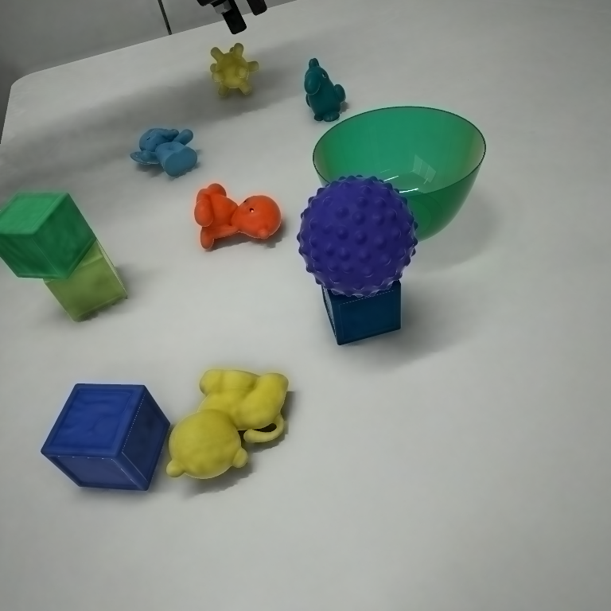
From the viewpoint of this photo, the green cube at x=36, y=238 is 39.7 centimetres away.
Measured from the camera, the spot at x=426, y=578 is 28.7 centimetres away.
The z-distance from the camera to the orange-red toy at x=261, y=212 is 49.3 centimetres.
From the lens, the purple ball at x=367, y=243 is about 31.5 centimetres away.
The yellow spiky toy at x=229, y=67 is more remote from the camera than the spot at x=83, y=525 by 38.5 centimetres.
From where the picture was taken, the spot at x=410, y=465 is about 33.3 centimetres away.
